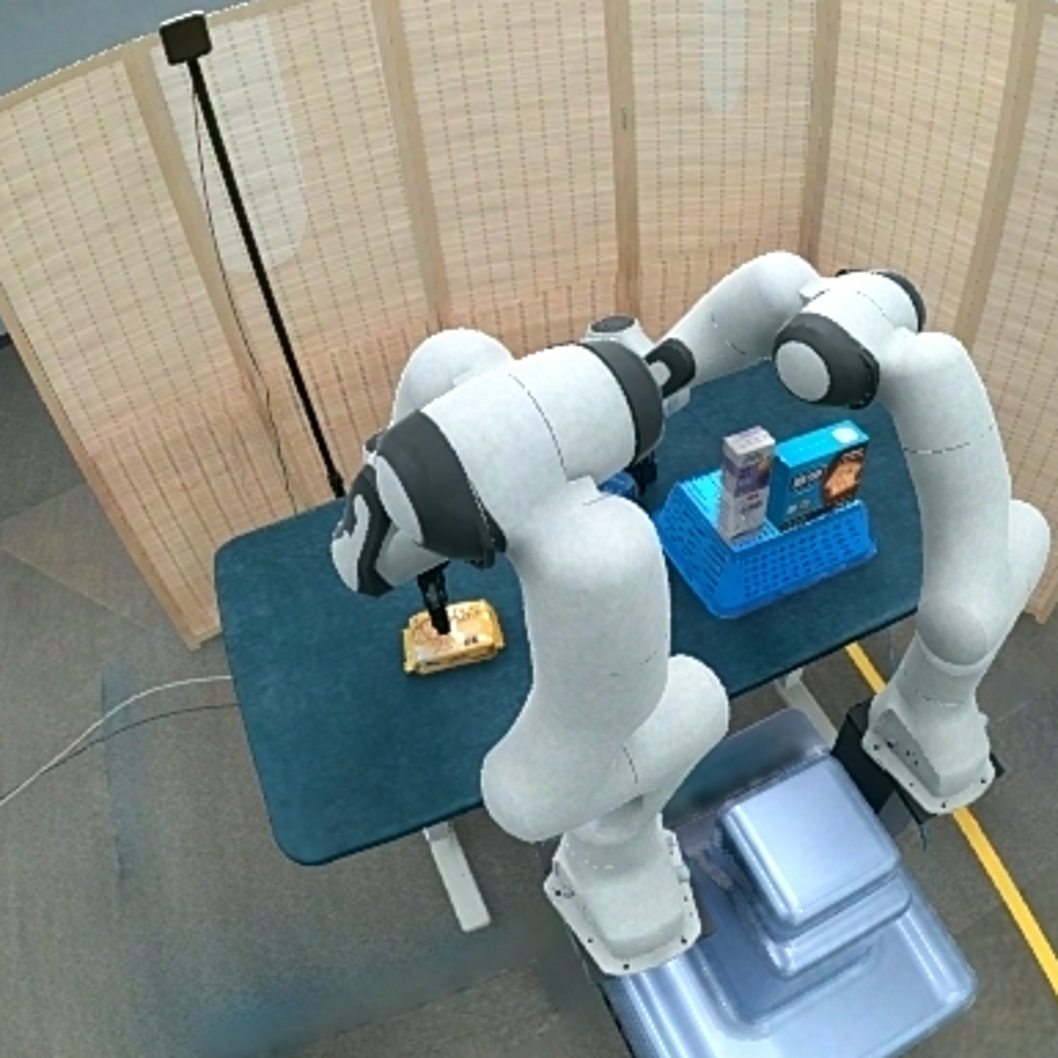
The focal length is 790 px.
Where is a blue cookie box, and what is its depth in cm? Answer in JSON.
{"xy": [823, 457], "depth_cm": 112.4}
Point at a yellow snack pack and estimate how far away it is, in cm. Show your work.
Position in the image: (424, 658)
Endpoints: (404, 647), (497, 625)
Size in pixels = √((497 - 404)² + (647 - 625)²) = 96 px
True size ≈ 15.3 cm
Depth = focal length × true size / size in pixels = 790 × 15.3 / 96 = 125.9 cm
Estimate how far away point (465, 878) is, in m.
1.811
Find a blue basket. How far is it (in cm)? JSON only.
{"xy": [691, 504], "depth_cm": 127.6}
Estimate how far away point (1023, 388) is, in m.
1.660
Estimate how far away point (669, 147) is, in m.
1.676
